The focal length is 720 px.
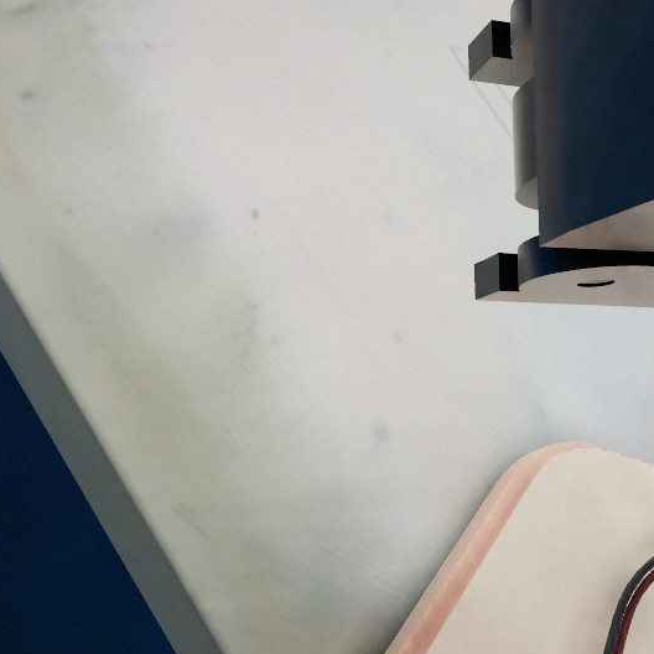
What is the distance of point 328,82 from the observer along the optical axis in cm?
22.0

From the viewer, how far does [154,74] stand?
0.19m

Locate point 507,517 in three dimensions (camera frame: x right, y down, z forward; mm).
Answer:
(42, 44, 165)

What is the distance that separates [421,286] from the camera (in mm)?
201

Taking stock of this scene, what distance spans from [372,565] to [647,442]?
0.337ft

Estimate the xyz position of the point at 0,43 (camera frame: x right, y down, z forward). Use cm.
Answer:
(-7.8, -6.6, 17.6)

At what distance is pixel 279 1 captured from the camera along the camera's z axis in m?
0.23

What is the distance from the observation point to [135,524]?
0.15 metres

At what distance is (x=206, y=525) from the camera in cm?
14.6

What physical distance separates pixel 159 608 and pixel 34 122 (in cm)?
11.7

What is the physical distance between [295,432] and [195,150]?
0.254 feet

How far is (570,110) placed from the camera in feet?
0.17

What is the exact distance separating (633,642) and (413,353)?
0.09 m

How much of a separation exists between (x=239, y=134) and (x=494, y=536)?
121 mm

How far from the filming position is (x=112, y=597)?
78.8 centimetres

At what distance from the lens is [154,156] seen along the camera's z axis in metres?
0.18

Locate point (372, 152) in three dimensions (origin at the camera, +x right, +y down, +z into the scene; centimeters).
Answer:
(1.3, -5.0, 21.5)
